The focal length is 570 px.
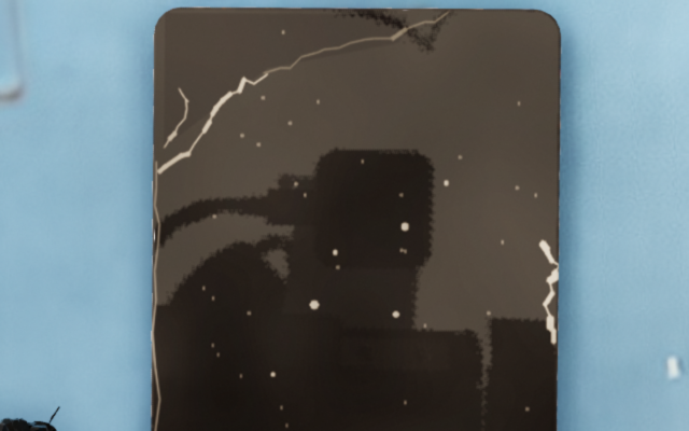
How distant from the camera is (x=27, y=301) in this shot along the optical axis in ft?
0.360

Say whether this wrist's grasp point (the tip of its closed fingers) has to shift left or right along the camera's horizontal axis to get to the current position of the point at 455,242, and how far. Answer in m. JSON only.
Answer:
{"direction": "right", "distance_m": 0.021}

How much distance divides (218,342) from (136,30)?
62 millimetres

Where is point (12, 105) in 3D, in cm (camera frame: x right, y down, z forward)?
(-6.4, -2.1, 11.0)

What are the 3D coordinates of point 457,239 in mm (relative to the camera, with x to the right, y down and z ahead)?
(20, 4, 102)

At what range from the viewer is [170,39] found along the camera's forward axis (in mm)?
102

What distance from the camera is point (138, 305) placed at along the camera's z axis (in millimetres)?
112

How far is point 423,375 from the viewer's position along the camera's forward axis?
0.102 metres

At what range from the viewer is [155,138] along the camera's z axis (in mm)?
103

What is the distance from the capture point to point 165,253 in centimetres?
10.3

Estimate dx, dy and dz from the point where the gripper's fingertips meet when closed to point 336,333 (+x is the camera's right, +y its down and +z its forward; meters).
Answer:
(0.000, -0.020, 0.009)

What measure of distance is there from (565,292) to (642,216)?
0.021m

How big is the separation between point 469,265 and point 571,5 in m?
0.055

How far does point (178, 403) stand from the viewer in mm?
103

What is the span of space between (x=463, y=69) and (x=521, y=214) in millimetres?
28

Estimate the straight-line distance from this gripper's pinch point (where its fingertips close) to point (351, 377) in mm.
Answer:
15

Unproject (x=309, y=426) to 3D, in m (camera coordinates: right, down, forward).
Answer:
(-0.006, 0.038, 0.103)

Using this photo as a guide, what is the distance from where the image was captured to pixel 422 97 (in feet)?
0.335

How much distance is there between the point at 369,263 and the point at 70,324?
60 mm

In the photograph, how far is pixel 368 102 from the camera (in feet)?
0.335

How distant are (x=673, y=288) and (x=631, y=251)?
0.036 feet
